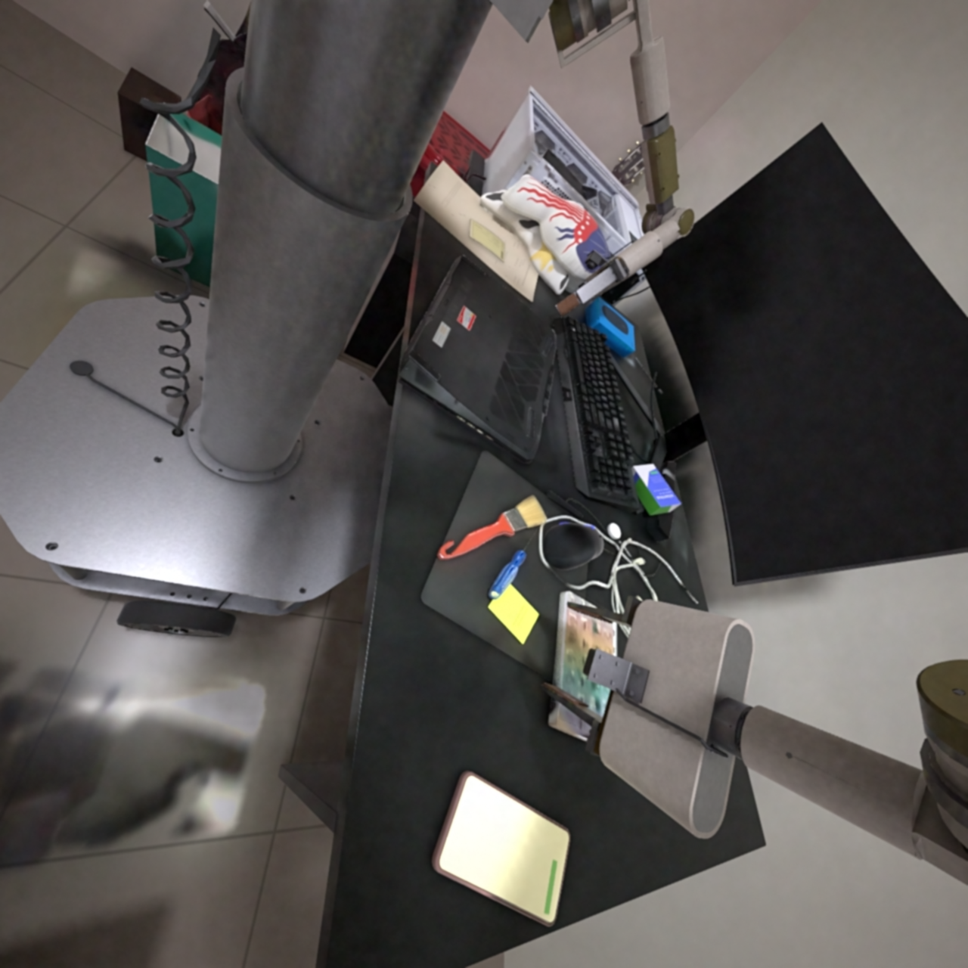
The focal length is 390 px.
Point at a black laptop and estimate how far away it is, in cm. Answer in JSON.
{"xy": [470, 318], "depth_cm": 64.5}
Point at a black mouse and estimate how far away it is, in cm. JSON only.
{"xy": [571, 553], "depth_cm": 55.4}
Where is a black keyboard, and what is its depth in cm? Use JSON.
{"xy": [585, 352], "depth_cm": 83.7}
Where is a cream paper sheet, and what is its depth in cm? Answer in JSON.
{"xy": [440, 201], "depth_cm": 76.8}
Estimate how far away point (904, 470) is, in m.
0.531
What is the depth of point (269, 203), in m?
0.317
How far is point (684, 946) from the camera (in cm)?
71.8
